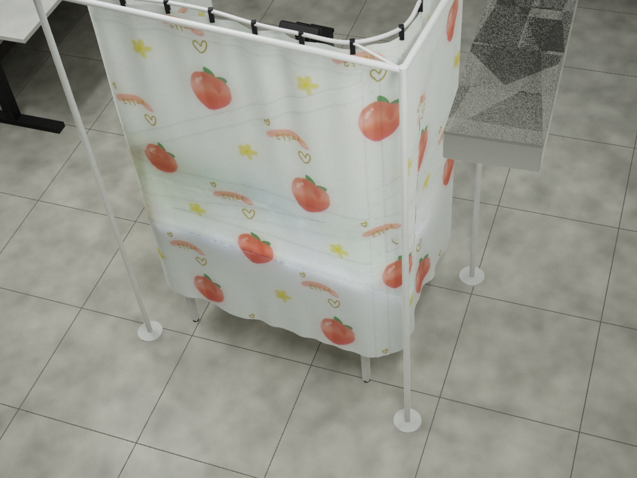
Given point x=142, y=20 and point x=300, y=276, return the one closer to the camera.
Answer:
point x=142, y=20
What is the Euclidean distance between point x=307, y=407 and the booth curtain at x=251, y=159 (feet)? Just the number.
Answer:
4.3
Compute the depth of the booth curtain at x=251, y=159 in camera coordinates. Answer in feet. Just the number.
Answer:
11.4
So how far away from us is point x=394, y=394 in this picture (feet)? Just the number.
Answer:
14.0
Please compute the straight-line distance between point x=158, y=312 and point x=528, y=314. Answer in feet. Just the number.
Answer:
5.8
